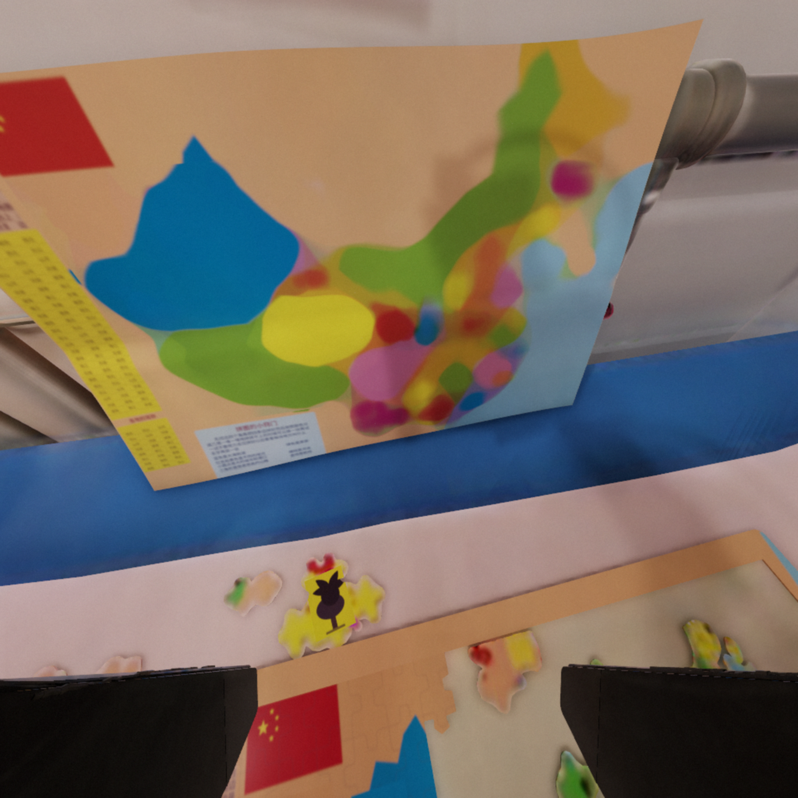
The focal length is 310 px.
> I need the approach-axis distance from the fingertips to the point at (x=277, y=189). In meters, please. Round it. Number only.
0.10
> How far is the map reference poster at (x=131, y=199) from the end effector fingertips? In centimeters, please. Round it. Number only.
24
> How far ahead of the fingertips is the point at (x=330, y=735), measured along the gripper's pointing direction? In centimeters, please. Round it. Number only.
10
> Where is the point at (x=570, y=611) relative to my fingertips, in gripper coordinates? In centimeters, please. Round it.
12 to the right, 8 down, 13 forward
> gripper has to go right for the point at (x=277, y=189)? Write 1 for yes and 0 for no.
0
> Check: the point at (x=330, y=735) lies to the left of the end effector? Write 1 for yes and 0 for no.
1
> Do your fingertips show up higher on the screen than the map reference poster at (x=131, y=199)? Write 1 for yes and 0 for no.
0
